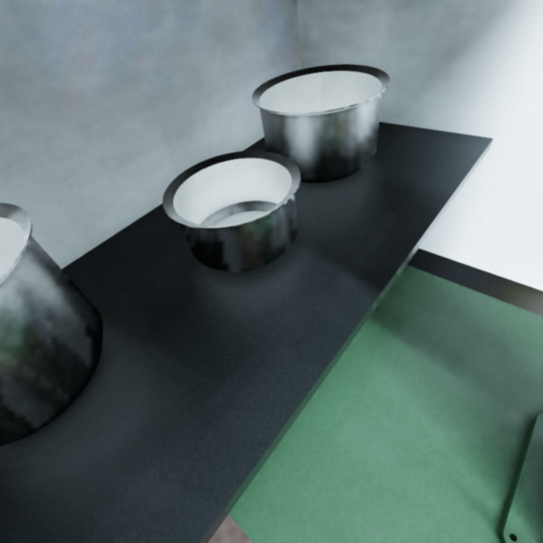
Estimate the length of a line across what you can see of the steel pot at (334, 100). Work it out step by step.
Actual size ≈ 22.5 cm
Edge pixels: (264, 138), (380, 109)
Size in pixels = √((380 − 264)² + (138 − 109)²) = 120 px
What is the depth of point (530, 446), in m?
0.384
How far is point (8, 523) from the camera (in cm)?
31.5
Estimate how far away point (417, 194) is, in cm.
58.3
